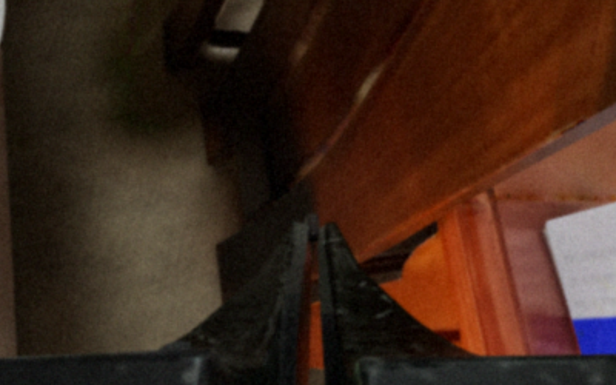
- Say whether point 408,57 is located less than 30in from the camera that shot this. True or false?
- true
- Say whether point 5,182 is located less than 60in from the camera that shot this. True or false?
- true
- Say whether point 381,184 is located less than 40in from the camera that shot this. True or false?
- true
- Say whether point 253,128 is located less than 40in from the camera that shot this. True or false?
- true
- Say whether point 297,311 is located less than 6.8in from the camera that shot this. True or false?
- true
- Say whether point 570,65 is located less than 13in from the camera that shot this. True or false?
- true
